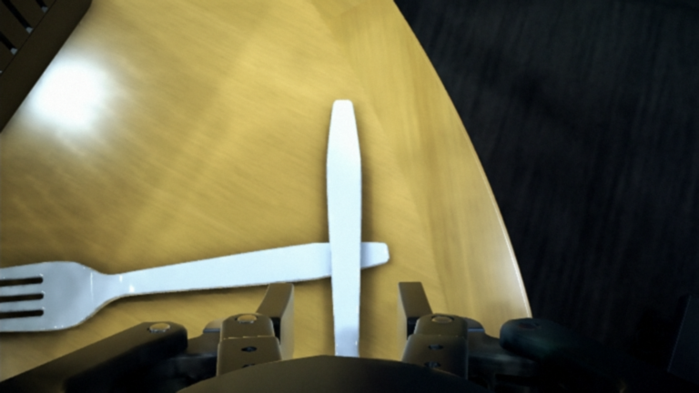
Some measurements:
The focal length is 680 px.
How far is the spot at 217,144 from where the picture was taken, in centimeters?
27.0 centimeters, roughly.
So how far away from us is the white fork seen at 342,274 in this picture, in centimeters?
Approximately 24.6 centimeters.
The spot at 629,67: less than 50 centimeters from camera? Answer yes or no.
No
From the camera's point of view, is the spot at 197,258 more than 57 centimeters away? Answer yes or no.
No
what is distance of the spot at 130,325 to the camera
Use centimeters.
I'd say 25.1 centimeters.
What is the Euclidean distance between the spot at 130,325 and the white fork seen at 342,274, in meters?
Best guess: 0.081 meters.
